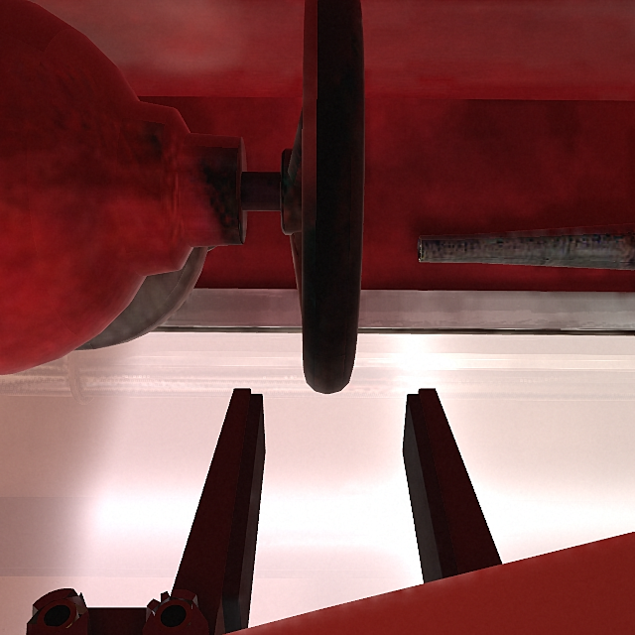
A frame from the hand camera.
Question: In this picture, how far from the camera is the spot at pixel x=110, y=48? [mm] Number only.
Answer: 452

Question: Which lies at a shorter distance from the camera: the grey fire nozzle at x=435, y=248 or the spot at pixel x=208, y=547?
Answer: spot at pixel x=208, y=547

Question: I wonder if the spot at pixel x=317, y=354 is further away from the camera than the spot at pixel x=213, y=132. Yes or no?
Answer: No.

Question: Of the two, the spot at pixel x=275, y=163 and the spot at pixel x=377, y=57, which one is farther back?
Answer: spot at pixel x=275, y=163

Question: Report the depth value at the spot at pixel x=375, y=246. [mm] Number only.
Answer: 623

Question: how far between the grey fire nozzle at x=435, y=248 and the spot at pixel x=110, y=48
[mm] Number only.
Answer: 292

